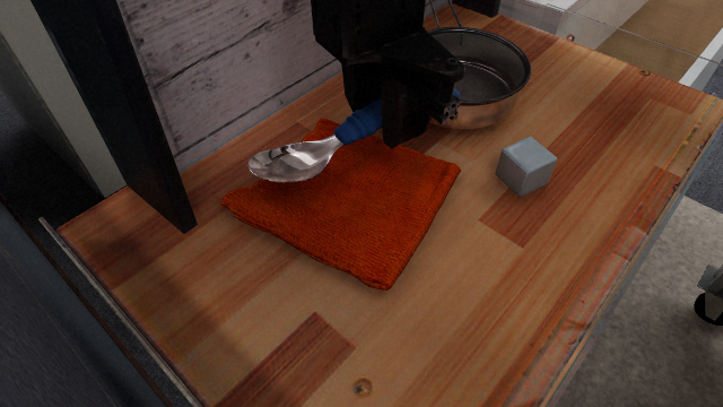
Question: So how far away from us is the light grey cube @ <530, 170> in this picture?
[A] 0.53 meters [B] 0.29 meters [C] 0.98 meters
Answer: [B] 0.29 meters

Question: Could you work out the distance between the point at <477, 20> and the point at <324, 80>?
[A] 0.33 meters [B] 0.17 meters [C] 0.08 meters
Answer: [B] 0.17 meters

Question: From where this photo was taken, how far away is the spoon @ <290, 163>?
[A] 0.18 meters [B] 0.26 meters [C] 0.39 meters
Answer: [B] 0.26 meters

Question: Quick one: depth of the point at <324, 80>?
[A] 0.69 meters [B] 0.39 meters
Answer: [B] 0.39 meters

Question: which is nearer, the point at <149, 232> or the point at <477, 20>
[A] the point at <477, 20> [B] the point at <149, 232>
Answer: [B] the point at <149, 232>

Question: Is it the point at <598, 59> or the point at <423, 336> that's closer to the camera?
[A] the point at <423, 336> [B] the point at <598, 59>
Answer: [A] the point at <423, 336>

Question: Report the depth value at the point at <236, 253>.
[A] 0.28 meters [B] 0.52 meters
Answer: [A] 0.28 meters

